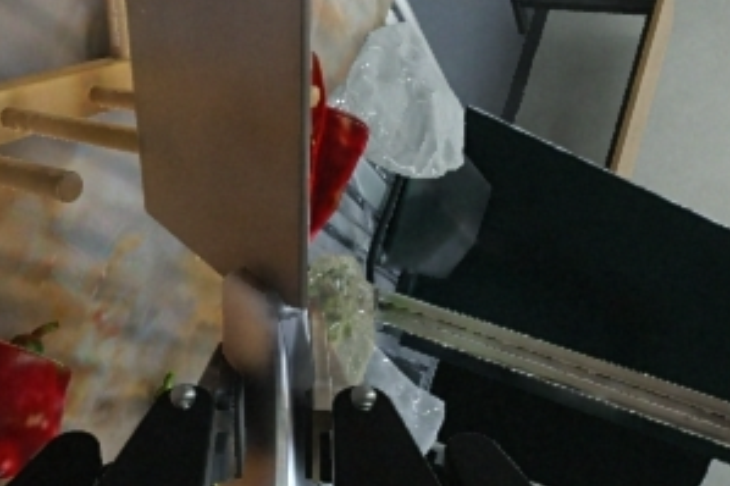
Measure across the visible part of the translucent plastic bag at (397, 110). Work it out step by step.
True size ≈ 12.6 cm
Edges: (361, 48), (436, 176)
Apparent size = √((436 - 361)² + (176 - 48)²) = 148 px
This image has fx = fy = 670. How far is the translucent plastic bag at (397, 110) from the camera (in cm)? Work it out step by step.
Distance from the camera = focal length × true size / apparent size = 670 × 12.6 / 148 = 57.0 cm
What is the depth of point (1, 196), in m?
0.292
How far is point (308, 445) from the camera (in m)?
0.141
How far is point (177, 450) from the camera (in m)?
0.117
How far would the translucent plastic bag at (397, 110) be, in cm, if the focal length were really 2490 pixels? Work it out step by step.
Distance from the camera = focal length × true size / apparent size = 2490 × 12.6 / 148 = 212.0 cm
